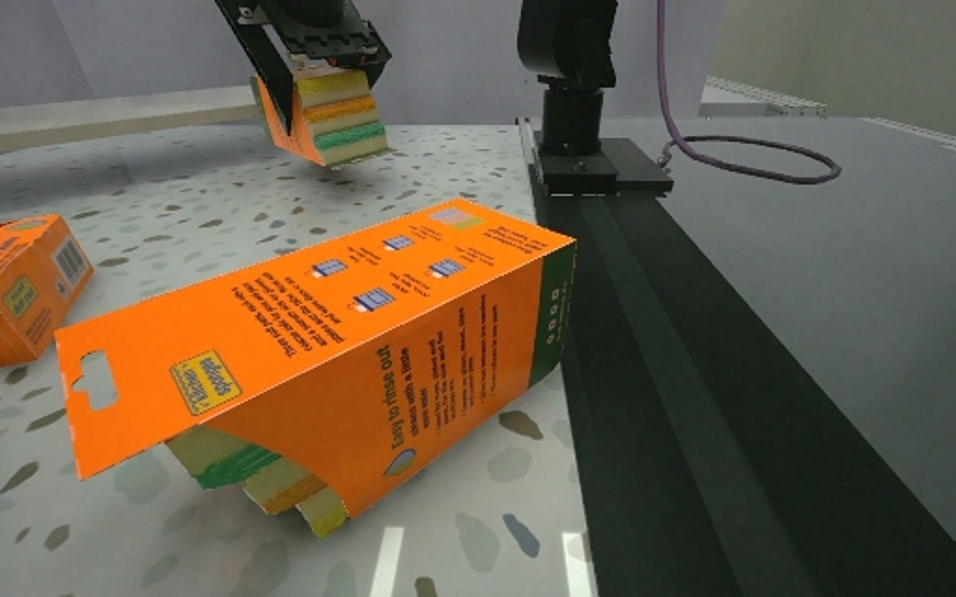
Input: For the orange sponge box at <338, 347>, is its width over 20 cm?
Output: No.
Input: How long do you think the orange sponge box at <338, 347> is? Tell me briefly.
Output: Around 15.7 cm, longest side.
